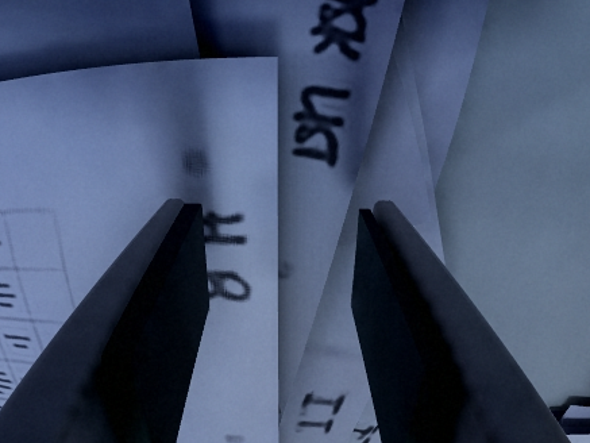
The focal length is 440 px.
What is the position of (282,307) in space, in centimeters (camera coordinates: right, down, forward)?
(-0.3, 2.3, 11.9)

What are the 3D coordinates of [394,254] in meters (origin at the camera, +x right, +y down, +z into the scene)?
(0.014, 0.005, 0.062)

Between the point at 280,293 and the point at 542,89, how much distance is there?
3.74 inches

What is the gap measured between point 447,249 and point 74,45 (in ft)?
0.380

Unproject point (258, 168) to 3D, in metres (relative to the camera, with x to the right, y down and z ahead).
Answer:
(-0.007, -0.011, 0.088)

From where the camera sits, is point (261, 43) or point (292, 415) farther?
point (292, 415)

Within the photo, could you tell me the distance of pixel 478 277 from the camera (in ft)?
0.438

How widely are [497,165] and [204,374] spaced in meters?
0.101

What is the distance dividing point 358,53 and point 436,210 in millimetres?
50

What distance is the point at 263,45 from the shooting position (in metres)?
0.093

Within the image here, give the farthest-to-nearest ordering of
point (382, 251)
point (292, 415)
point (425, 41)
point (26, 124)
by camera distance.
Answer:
point (292, 415), point (425, 41), point (26, 124), point (382, 251)

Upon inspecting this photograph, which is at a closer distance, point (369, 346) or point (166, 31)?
point (369, 346)

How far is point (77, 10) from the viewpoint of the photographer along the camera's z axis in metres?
0.084

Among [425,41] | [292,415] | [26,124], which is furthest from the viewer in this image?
[292,415]

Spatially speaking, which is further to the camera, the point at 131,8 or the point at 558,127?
the point at 558,127

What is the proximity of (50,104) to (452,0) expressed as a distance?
0.325ft

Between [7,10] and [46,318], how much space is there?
0.079m

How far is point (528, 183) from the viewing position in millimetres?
121

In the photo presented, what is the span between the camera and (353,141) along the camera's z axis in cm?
10.2

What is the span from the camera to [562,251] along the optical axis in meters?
0.131

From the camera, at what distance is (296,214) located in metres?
0.108

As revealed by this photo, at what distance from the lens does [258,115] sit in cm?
8.4

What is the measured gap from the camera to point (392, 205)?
7.4 centimetres
